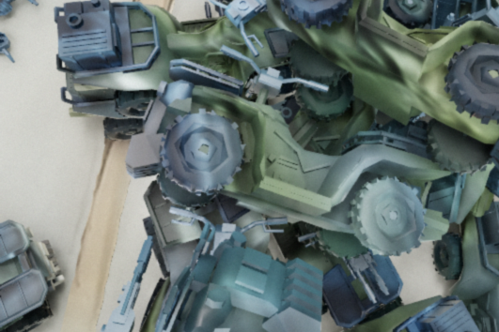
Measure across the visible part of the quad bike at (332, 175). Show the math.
Actual size ≈ 19.9 cm
Edges: (148, 105), (448, 219)
Size in pixels = √((448 - 148)² + (219 - 105)²) = 321 px
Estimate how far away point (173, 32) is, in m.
0.384
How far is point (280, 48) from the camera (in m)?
0.369
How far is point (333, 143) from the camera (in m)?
0.364
